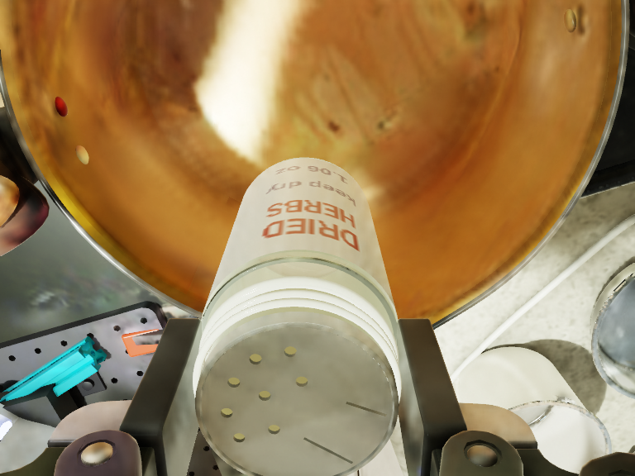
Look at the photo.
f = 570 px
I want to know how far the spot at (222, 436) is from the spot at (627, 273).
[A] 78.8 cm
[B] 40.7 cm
B
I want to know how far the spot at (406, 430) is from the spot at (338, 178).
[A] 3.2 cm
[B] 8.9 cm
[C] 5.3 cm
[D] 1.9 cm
B
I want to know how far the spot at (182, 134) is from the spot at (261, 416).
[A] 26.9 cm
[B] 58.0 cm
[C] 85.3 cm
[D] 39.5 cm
A
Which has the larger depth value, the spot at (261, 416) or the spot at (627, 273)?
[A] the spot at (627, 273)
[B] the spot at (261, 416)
A
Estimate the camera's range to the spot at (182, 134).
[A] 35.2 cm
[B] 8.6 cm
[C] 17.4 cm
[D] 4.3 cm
A
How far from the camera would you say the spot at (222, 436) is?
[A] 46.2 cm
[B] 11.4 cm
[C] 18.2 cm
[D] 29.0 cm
B
